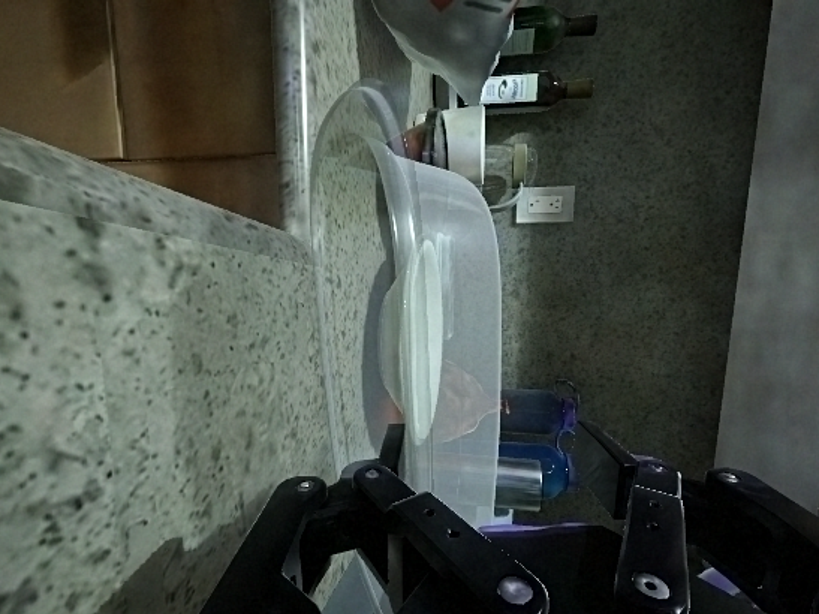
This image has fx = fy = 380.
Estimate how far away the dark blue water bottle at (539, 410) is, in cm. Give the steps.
True span ≈ 9.2 cm
Edges: (539, 389), (539, 435)
Span in the image = 435 − 389 = 46 px
Distance from the camera = focal length × true span / span in the image = 380 × 9.2 / 46 = 76.0 cm
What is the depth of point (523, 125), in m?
0.769
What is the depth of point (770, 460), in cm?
64.4
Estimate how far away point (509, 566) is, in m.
0.073
